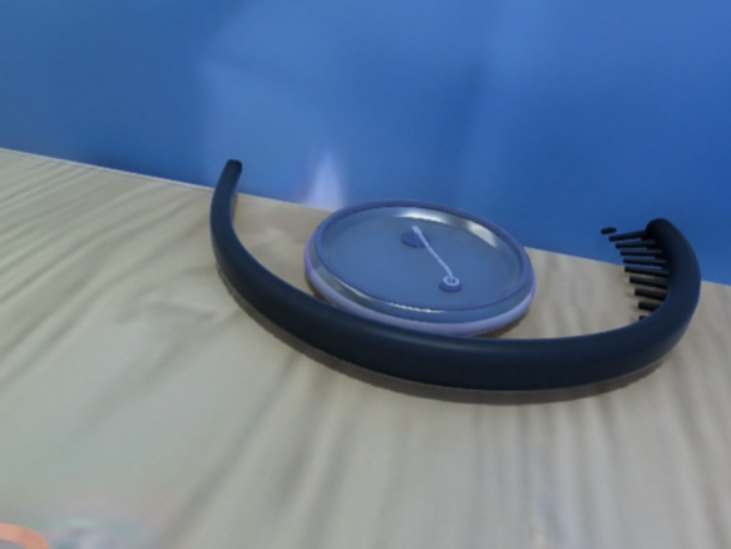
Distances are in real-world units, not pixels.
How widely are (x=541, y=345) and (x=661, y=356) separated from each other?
3.1 centimetres

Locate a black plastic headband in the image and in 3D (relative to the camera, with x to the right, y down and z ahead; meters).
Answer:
[272,292], at (-0.019, 0.004, 0.109)

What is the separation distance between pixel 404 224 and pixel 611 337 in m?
0.066

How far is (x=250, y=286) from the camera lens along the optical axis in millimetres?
113

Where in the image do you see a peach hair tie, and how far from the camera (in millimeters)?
(28,540), 65 millimeters

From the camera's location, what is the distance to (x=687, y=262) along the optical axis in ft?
0.437

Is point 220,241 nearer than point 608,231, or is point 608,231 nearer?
point 220,241

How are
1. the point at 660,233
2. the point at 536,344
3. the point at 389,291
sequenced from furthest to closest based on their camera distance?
the point at 660,233 → the point at 389,291 → the point at 536,344

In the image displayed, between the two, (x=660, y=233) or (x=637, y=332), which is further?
(x=660, y=233)

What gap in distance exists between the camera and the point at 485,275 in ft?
0.441

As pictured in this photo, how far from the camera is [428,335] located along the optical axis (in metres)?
0.098

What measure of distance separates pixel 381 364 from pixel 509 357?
0.076 feet

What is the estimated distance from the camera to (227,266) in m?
0.120

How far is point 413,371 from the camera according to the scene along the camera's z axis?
0.324 feet

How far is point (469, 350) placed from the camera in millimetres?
97

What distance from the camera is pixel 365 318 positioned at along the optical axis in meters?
0.101

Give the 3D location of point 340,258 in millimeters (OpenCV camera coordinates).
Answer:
(-6, -4, 134)

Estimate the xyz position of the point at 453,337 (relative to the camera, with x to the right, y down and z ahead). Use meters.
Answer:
(0.016, 0.012, 0.098)
